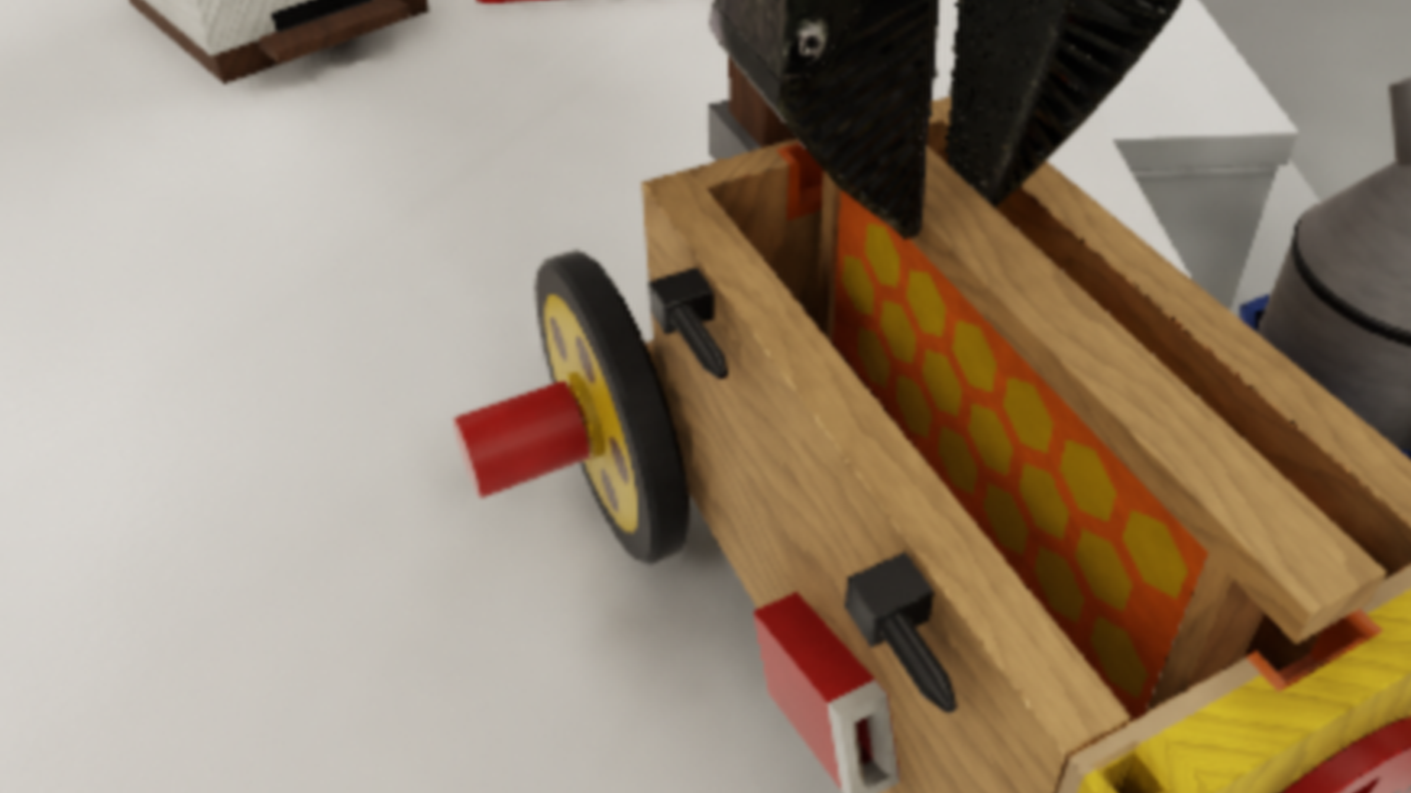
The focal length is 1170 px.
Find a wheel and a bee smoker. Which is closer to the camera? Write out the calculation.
Wheel: at (613, 470), depth ≈ 28.6 cm
Bee smoker: at (1396, 305), depth ≈ 20.2 cm
Compare the depths: 20.2 < 28.6
Closer to the camera: bee smoker
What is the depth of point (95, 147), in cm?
44.7
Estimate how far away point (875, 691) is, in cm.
19.8
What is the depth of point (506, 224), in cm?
41.6
